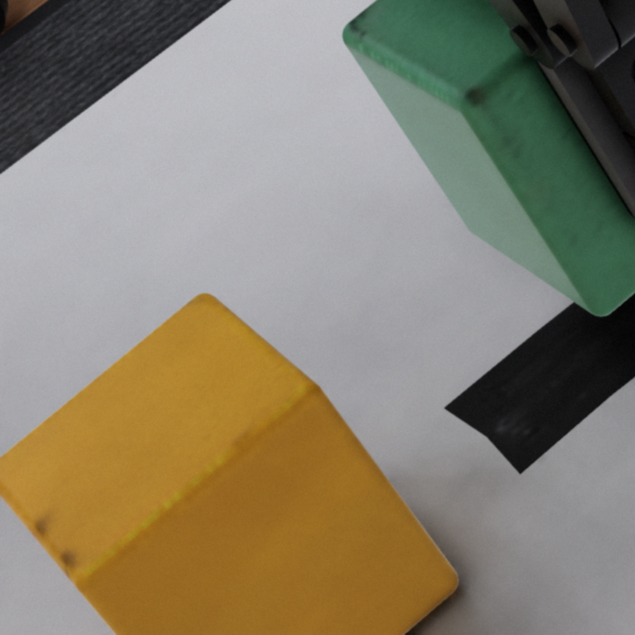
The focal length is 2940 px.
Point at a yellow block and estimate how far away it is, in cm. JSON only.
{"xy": [165, 448], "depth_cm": 45.1}
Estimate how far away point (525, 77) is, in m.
0.45
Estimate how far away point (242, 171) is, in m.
0.61
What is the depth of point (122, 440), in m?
0.46
